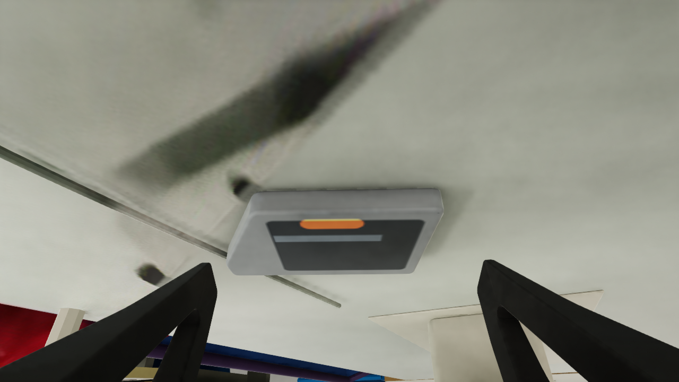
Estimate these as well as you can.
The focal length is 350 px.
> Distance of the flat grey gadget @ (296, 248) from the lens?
15.2 centimetres
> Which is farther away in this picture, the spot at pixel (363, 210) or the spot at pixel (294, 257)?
the spot at pixel (294, 257)
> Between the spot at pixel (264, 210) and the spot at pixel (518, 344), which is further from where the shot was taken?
the spot at pixel (264, 210)
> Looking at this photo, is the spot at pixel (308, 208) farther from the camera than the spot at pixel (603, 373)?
yep
